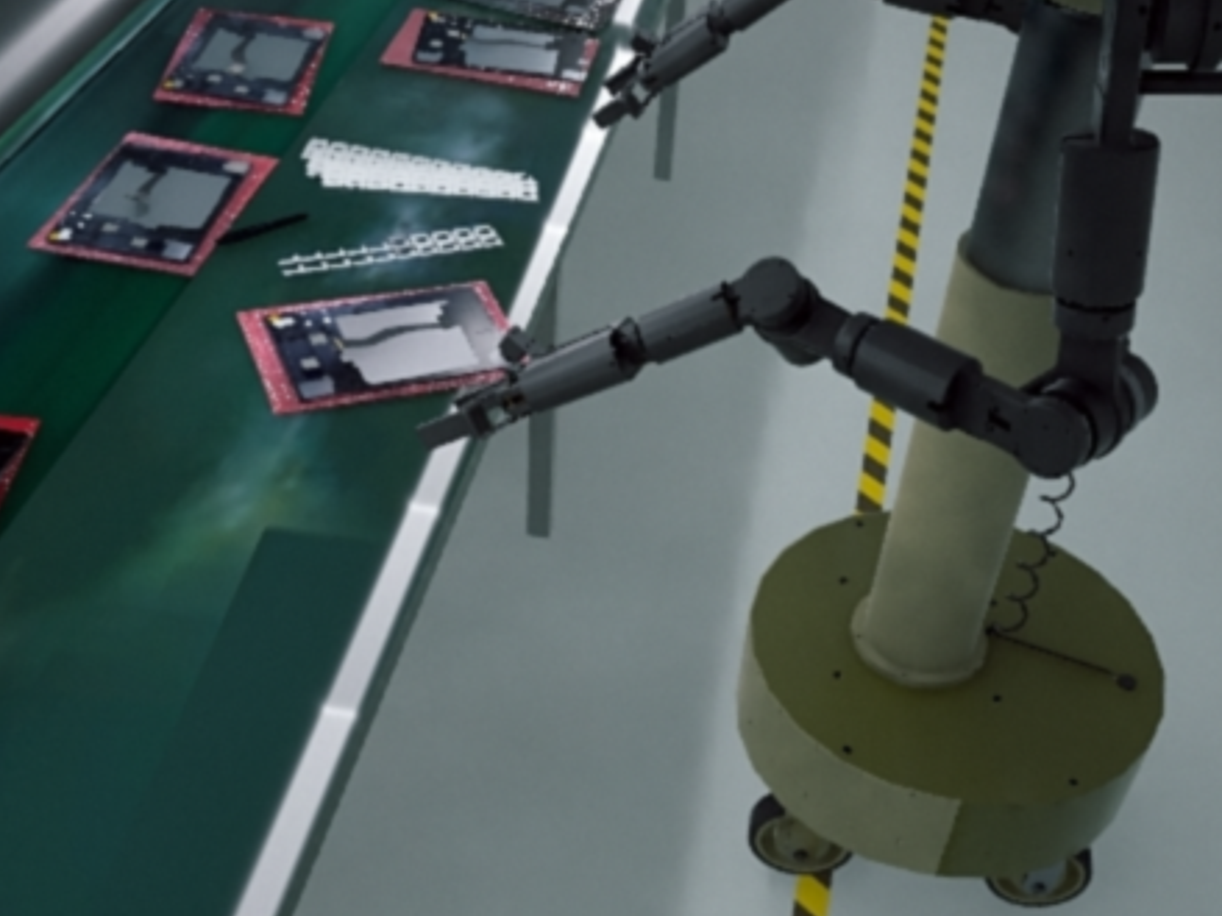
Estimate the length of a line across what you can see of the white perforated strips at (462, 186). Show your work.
Physical span ~ 27.5 cm
Endpoints: (323, 177), (539, 192)
Span in pixels = sqrt((539 - 323)**2 + (192 - 177)**2) = 217 px
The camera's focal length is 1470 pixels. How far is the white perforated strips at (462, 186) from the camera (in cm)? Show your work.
Depth = focal length * physical span / span in pixels = 1470 * 27.5 / 217 = 186.3 cm
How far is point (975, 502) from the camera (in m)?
1.774
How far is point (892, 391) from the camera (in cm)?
122.7
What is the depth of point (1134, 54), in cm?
103.4
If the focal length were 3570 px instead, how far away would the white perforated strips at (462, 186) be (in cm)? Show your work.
Depth = focal length * physical span / span in pixels = 3570 * 27.5 / 217 = 452.4 cm
